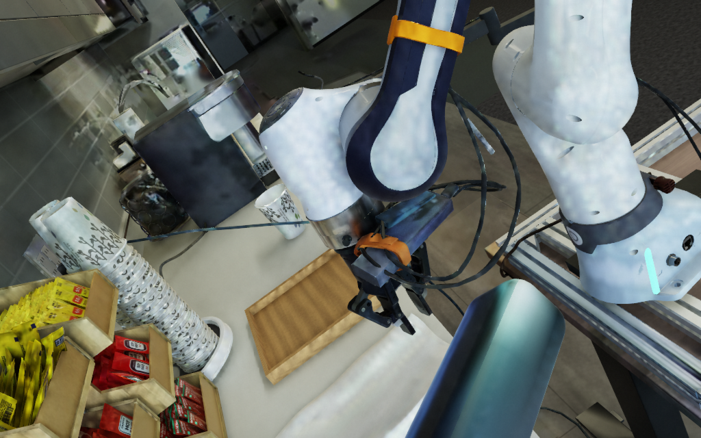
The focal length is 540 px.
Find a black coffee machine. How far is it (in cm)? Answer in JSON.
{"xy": [186, 148], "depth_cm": 151.9}
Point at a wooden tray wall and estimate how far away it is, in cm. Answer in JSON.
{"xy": [308, 268], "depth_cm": 110.4}
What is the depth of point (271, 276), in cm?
120.4
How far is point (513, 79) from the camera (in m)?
0.655
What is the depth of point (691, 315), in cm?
71.7
